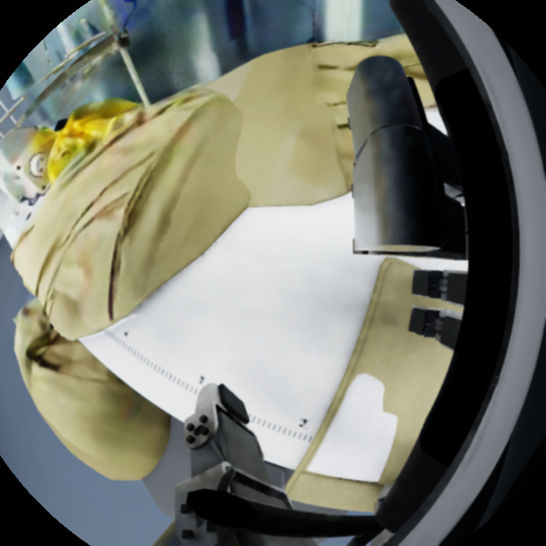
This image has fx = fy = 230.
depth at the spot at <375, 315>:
7.6 inches
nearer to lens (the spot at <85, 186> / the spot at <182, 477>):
the spot at <85, 186>
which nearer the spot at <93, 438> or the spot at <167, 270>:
the spot at <167, 270>
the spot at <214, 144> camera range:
10.2 inches
